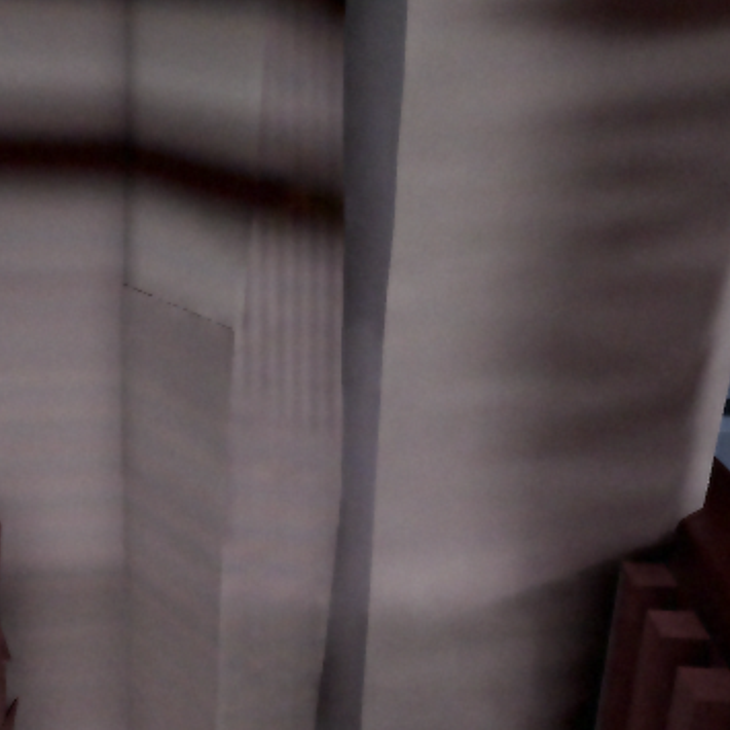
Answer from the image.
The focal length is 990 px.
How far is the spot at pixel (716, 504) from the spot at pixel (103, 112)? In mm, please.
=> 35 mm
What's the z-distance of the spot at pixel (276, 455) from the camera? In mm, please.
=> 43 mm
How much distance separates the camera from the spot at pixel (560, 107)? In mm, please.
=> 38 mm
Looking at this photo, what's the depth of the spot at pixel (716, 504)? In mm, please.
=> 51 mm
